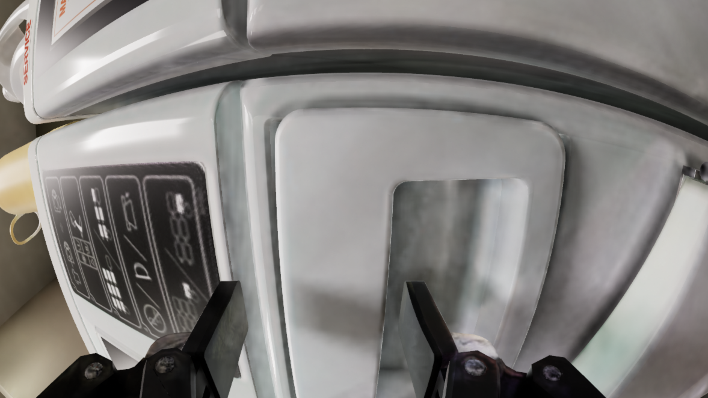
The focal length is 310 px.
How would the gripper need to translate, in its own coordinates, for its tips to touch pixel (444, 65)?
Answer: right 5.7 centimeters; up 8.9 centimeters; forward 5.7 centimeters
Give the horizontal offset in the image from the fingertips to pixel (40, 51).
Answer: left 21.2 centimeters
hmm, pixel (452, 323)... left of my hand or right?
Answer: right
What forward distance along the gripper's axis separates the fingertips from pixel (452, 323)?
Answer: 0.9 centimeters
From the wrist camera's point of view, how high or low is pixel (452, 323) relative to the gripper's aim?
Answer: down 1.9 centimeters
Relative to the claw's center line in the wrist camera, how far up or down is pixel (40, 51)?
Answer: up 13.8 centimeters
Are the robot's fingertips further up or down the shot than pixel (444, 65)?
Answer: down
